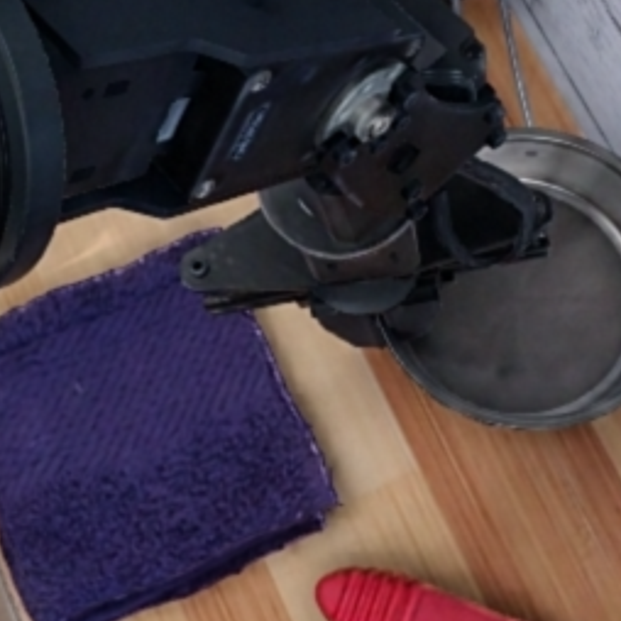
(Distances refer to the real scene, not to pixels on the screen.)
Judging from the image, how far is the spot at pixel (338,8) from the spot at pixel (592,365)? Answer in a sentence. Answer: Taking depth into account, the spot at pixel (338,8) and the spot at pixel (592,365) are 21.5 cm apart.
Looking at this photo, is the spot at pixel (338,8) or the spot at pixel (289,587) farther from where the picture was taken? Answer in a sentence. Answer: For the spot at pixel (338,8) versus the spot at pixel (289,587), the deeper object is the spot at pixel (289,587).
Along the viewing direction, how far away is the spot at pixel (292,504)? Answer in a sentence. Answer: The distance from the camera to the spot at pixel (292,504) is 36.7 cm.
